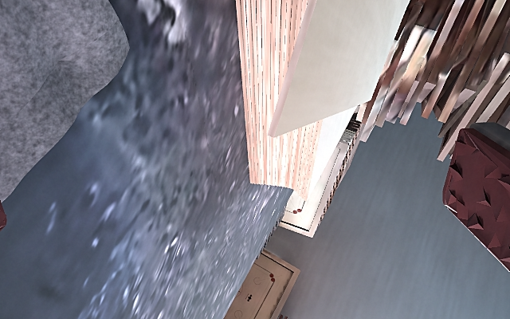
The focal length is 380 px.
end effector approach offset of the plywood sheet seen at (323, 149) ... 32.2 cm
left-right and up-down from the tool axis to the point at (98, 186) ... Left by 7.7 cm / down by 7.5 cm
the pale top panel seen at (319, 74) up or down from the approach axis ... Down
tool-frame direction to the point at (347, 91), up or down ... Down
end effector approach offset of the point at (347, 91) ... 26.9 cm
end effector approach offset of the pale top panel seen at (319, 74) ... 14.4 cm
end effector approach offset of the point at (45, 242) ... 9.9 cm
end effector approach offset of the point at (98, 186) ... 12.8 cm
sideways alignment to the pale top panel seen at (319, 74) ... Right by 5.0 cm
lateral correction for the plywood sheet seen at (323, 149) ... Right
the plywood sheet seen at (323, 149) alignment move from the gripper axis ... Right by 10.5 cm / down by 14.8 cm
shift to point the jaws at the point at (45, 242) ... Left by 9.8 cm / down by 9.1 cm
